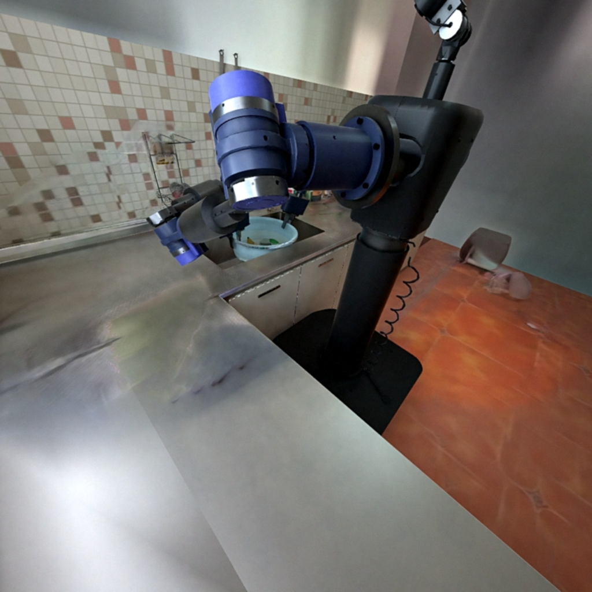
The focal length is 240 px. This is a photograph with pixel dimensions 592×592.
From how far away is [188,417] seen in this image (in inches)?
19.45

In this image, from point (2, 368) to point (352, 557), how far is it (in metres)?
0.78

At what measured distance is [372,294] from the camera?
2.514 feet

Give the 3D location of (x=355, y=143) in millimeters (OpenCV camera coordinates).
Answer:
(98, -252, 404)

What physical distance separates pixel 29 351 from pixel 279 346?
30.86 inches

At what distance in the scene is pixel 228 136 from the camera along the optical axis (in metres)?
0.32

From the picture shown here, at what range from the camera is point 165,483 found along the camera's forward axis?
16.05 inches

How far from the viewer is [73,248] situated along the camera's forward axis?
0.93 metres

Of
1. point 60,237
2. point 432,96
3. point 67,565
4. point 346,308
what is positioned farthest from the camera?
point 60,237

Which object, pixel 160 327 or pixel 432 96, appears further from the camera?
pixel 160 327

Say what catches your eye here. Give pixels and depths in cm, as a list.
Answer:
- wire rack (169, 149): 101.2 cm

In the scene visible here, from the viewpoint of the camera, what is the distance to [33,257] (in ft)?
2.83

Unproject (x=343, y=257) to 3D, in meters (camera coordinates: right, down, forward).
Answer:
(0.262, -0.214, 1.354)

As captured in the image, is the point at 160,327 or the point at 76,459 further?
the point at 160,327

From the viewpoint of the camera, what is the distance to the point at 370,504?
41.3cm

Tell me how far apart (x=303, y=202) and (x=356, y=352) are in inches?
31.12

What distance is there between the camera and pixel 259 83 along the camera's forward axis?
0.32 metres

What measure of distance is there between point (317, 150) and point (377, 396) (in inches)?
35.98
